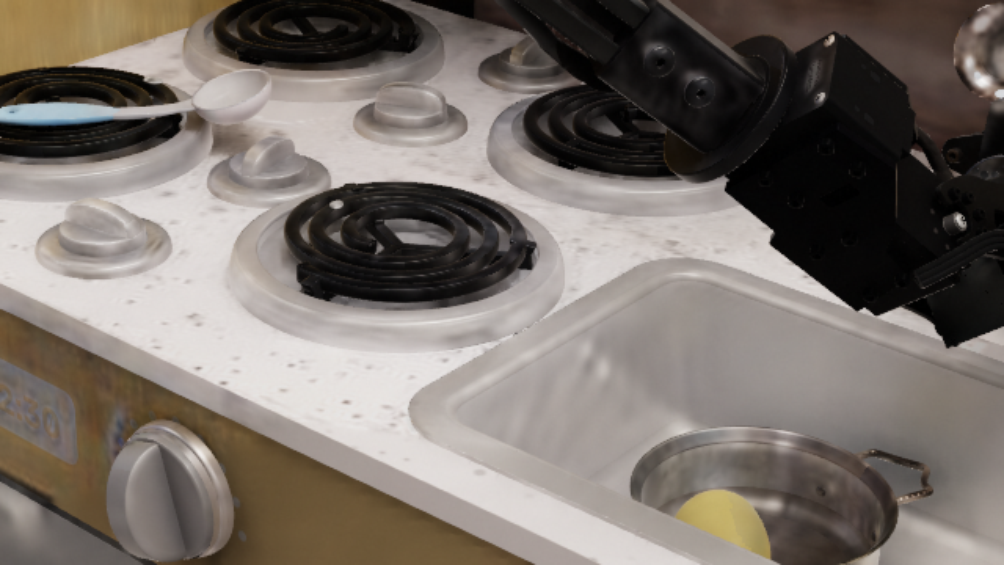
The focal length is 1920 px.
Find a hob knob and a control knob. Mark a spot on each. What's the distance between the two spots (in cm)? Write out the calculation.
Hob knob: at (432, 105), depth ~ 91.0 cm
Control knob: at (176, 524), depth ~ 71.8 cm
Difference in the image plane ~ 19.6 cm
Depth difference = 91.0 - 71.8 = 19.2 cm
Straight-line distance = sqrt(difference in the image plane**2 + depth difference**2) = sqrt(19.6**2 + 19.2**2) = 27.4 cm
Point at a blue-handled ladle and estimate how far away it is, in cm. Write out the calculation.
Position in the image: (251, 93)
Edge pixels: (53, 125), (271, 91)
Apparent size = sqrt((271 - 53)**2 + (125 - 91)**2) = 221 px
Physical size ~ 9.7 cm
Distance from the camera = focal length * physical size / apparent size = 1920 * 9.7 / 221 = 84.3 cm
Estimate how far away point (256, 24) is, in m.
1.026
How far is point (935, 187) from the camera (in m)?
0.570
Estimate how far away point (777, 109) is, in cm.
52.7
